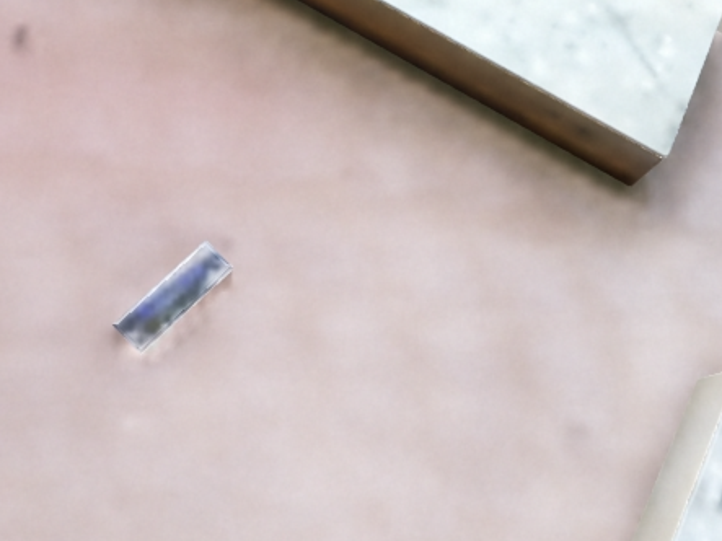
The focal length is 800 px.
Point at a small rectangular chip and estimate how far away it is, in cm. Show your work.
Pixel: (188, 272)
Endpoints: (126, 340), (218, 254)
Apparent size = sqrt((218 - 126)**2 + (340 - 254)**2) = 126 px
True size ~ 2.1 cm
Distance from the camera = focal length * true size / apparent size = 800 * 2.1 / 126 = 13.3 cm
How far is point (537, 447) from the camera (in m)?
0.134
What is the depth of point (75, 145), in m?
0.146
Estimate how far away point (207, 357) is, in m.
0.135
